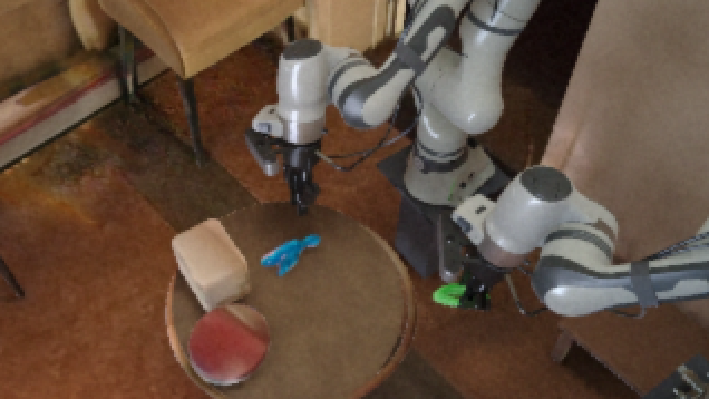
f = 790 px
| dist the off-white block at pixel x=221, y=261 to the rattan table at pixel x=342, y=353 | 0.3 m. |
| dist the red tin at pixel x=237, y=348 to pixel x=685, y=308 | 1.2 m. |
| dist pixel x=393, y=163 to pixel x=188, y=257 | 0.7 m. |
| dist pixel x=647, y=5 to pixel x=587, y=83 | 0.3 m. |
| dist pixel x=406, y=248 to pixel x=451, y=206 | 0.3 m. |
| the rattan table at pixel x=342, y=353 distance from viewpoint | 1.5 m. |
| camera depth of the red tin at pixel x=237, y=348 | 1.4 m. |
